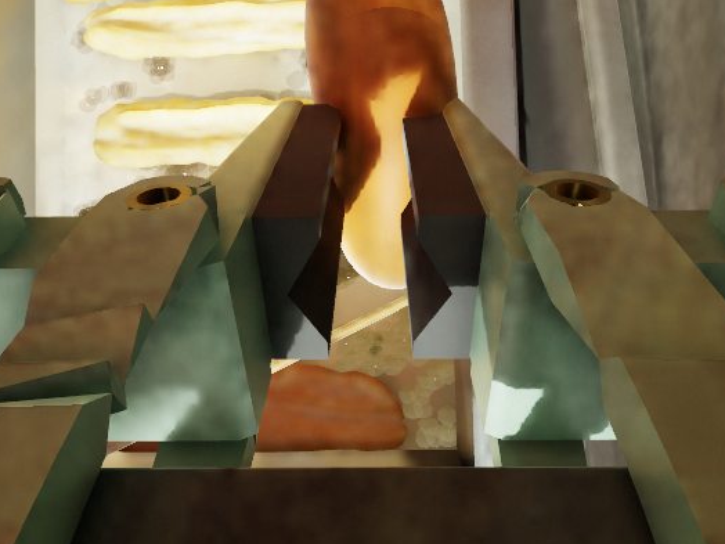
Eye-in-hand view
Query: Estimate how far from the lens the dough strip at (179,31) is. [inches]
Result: 20.7
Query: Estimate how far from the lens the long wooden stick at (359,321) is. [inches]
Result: 14.3
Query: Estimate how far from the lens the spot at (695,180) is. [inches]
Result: 10.4
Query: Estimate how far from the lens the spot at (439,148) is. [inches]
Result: 2.9
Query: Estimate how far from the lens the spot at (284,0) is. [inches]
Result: 20.0
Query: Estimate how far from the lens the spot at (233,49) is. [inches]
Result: 20.7
